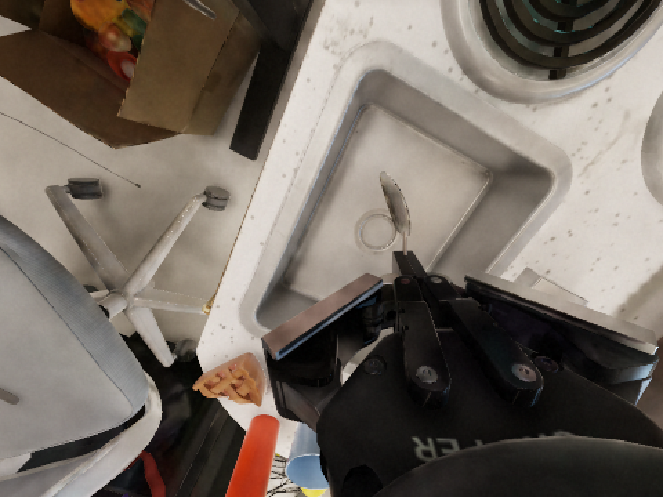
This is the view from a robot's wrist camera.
[request] Estimate how far the spot at pixel (x=561, y=358) lies from the red sauce bottle at pixel (x=263, y=449) in the physical scene.
[reply] 27.0 cm
[request] Estimate how far the brown pie slice at pixel (x=223, y=383) lies from the spot at pixel (x=401, y=366) in the physical scene.
[reply] 22.9 cm
[request] Estimate how far the spot at pixel (x=11, y=435) lies from the spot at pixel (x=323, y=261) in the physical scene.
[reply] 70.4 cm
[request] Estimate how far the spot at pixel (x=652, y=423) lies from the spot at pixel (x=448, y=409) in the physical scene.
[reply] 4.7 cm
[request] Is the brown pie slice at pixel (x=223, y=383) set back farther from the camera than the spot at pixel (x=448, y=409)?
[reply] yes
[request] The spot at pixel (x=323, y=261) — depth?
[reply] 29.0 cm
